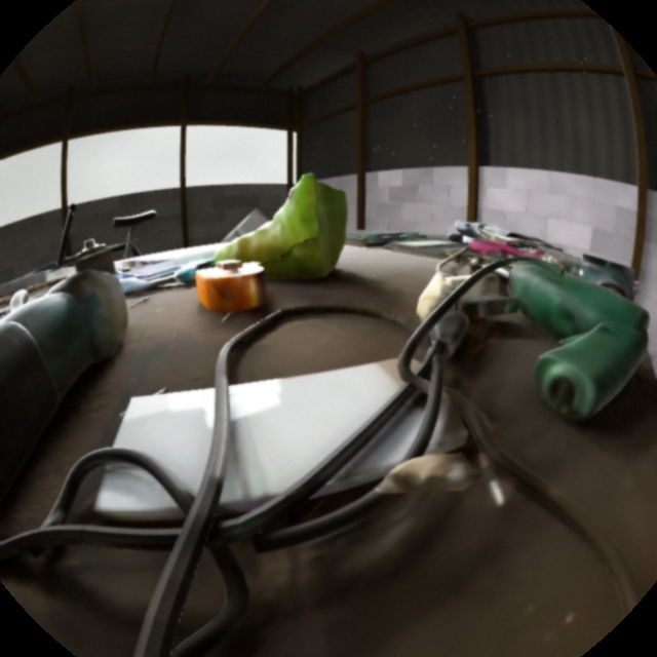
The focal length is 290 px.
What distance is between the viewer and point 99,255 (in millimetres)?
180

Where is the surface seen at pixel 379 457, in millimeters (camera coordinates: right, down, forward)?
(19, 48, 98)

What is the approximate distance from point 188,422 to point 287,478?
55 millimetres

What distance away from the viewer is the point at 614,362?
0.101 metres

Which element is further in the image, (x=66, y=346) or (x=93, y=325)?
(x=93, y=325)

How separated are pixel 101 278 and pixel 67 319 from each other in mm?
48

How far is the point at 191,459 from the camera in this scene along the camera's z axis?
0.093 meters

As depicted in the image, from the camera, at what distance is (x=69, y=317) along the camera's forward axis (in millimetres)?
127

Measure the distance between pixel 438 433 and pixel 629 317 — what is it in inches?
7.02

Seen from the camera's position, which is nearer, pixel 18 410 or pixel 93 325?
pixel 18 410

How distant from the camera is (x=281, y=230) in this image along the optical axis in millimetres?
335

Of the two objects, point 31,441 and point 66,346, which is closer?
point 31,441

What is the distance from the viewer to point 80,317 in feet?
0.461

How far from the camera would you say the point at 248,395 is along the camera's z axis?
0.134 meters

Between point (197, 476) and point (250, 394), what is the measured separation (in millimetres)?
54

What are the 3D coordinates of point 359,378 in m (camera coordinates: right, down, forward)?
(0.017, 0.027, 0.150)

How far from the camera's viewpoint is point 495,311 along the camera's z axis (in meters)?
0.232
